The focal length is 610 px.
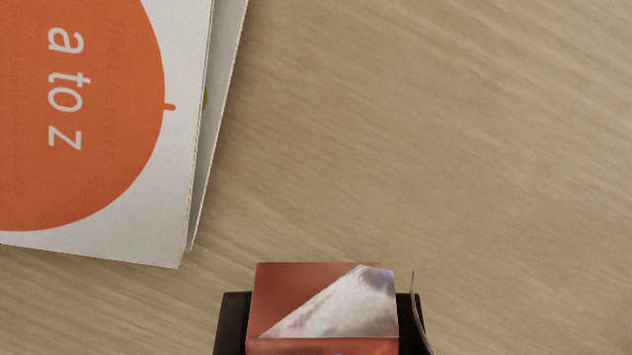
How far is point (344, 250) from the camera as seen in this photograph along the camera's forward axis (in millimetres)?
185

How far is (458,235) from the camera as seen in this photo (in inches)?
7.22

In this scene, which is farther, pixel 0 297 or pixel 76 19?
pixel 0 297

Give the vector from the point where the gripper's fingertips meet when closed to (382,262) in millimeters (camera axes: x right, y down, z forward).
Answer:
(20, -5, 55)

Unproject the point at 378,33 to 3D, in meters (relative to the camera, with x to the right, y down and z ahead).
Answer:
(0.016, -0.037, 0.157)

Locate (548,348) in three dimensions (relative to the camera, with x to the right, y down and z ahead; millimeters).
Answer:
(78, 57, 203)

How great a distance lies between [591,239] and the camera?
7.29 inches

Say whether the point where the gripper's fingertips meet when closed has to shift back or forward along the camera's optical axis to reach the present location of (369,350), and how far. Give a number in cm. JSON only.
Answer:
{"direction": "back", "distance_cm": 2.3}

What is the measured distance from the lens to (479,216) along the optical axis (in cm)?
18.1

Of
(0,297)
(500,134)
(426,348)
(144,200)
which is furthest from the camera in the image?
(0,297)

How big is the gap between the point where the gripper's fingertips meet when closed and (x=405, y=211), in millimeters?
58

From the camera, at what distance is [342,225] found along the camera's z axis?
181 millimetres

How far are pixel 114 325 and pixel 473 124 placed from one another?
128 mm

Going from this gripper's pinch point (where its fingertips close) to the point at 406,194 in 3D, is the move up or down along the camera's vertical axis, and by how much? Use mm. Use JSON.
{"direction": "up", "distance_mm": 26}

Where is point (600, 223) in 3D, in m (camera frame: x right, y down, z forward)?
(0.086, 0.014, 0.183)

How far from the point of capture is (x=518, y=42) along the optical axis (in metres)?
0.159

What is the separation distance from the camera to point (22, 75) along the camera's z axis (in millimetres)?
132

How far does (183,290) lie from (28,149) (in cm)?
7.0

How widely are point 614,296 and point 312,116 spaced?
0.115 metres

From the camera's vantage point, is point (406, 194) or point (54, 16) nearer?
point (54, 16)

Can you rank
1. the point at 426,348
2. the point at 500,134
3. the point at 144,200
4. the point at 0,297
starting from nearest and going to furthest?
the point at 426,348 < the point at 144,200 < the point at 500,134 < the point at 0,297

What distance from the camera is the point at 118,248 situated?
0.498 feet

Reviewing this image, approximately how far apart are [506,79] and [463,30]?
0.060 ft

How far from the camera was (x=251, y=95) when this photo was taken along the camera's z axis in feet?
0.535

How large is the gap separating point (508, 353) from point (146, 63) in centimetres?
15.0

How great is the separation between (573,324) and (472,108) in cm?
8.6
